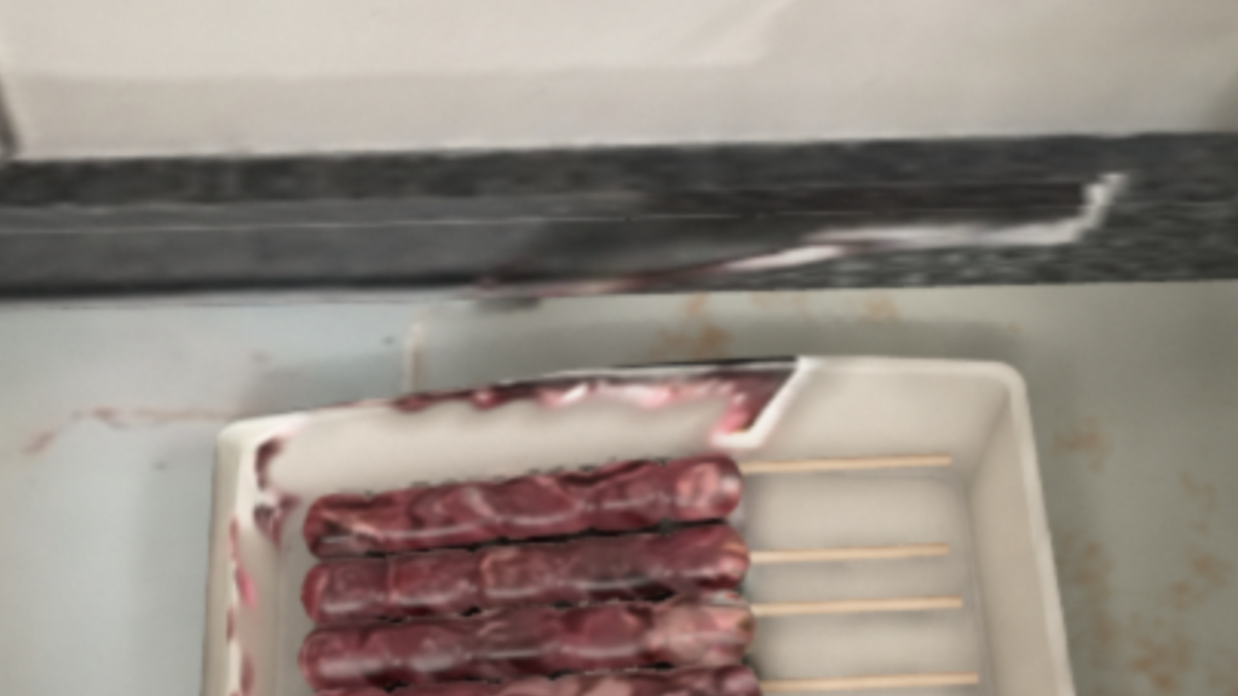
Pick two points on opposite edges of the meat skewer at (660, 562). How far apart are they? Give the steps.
Actual span ≈ 18.5 cm
Edge pixels: (300, 594), (857, 545)
Span in pixels = √((857 − 300)² + (594 − 545)²) = 559 px
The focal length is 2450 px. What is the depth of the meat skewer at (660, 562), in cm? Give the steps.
Depth = focal length × actual span ÷ span in pixels = 2450 × 18.5 ÷ 559 = 81.1 cm
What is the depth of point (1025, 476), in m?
0.789
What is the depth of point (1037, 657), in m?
0.764
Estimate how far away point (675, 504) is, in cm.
82.1
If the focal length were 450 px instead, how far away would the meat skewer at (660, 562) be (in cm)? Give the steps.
Depth = focal length × actual span ÷ span in pixels = 450 × 18.5 ÷ 559 = 14.9 cm
